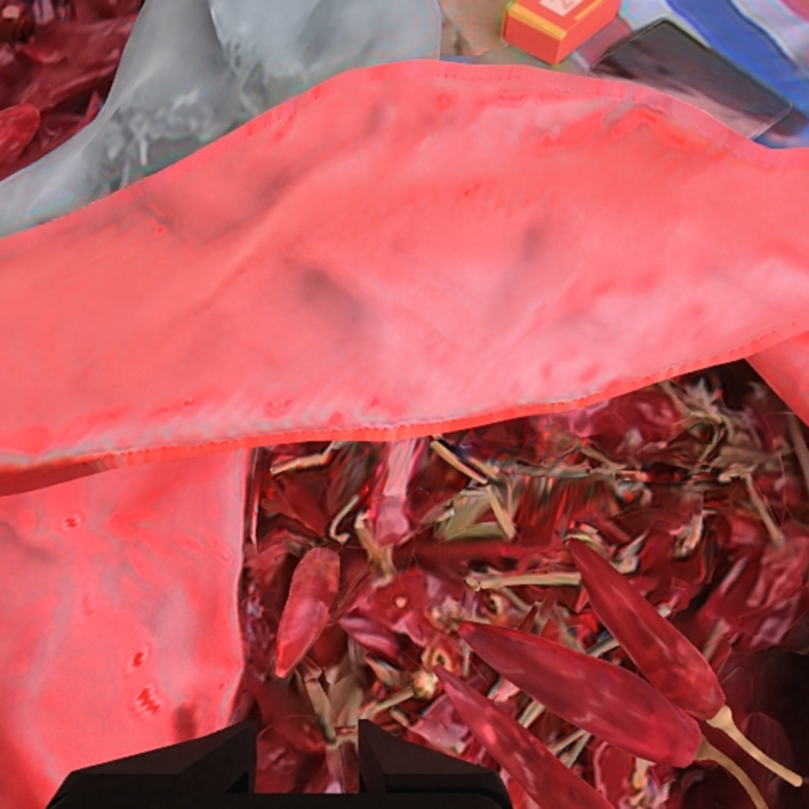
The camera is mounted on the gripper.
Gripper-to-red chili at pixel (x=548, y=787) alignment offset, please. Give it in inches. right: 3.4 / down: 2.4
The gripper must shift which way to line up with the pinkish red chili at pixel (x=292, y=646), left or right? left
Work out how far the gripper fingertips are from point (x=35, y=229). Give it in inches. Number only. 7.1
fingertips to the pinkish red chili at pixel (x=292, y=646), forward component along the approach axis only, in inches? Number only. 3.6
